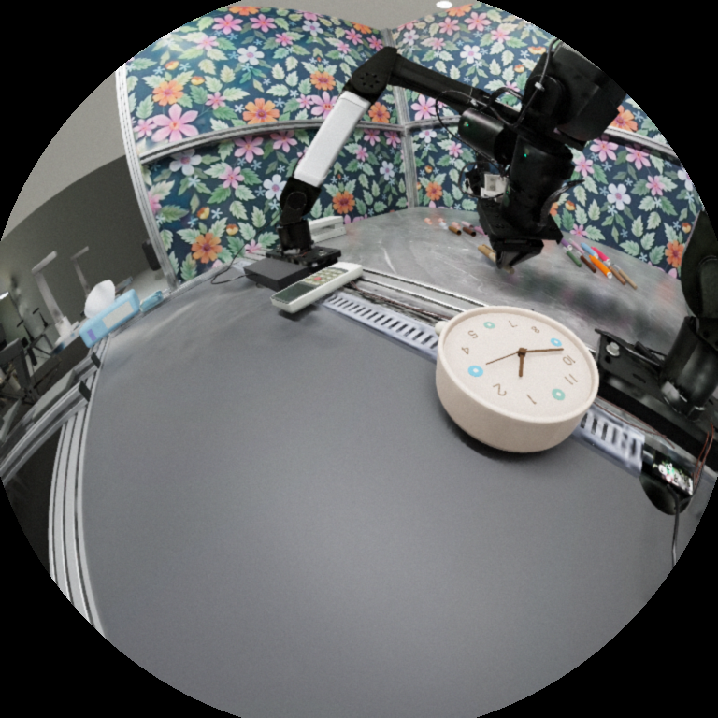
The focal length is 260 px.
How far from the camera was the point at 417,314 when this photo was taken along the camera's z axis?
0.933 feet

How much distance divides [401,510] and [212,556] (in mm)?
128

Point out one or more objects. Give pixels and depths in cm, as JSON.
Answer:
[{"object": "tissue pack", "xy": [106, 308], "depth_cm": 44.2}, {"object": "beige clock", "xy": [535, 400], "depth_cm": 12.8}, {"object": "white remote control", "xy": [291, 300], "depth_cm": 31.0}]

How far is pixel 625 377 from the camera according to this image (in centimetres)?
13.0

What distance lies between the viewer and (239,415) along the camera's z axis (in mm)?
212

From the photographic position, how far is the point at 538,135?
0.446 ft

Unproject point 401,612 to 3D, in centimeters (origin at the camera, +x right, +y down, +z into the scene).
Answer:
(2.2, 13.1, 8.7)

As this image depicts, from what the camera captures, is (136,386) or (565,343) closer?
(565,343)

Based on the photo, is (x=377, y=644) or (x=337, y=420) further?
(x=337, y=420)

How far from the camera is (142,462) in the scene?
17.5 centimetres

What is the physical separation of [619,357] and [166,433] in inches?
16.93

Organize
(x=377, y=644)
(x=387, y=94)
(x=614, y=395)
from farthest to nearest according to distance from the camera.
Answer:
(x=387, y=94), (x=614, y=395), (x=377, y=644)

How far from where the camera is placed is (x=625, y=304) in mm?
254

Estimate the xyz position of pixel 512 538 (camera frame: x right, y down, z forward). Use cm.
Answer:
(8.8, 10.3, 10.6)

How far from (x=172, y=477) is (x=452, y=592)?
22.0 centimetres

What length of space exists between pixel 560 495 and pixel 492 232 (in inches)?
10.16

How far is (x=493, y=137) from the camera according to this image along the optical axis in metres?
0.169

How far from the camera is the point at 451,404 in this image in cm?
15.7
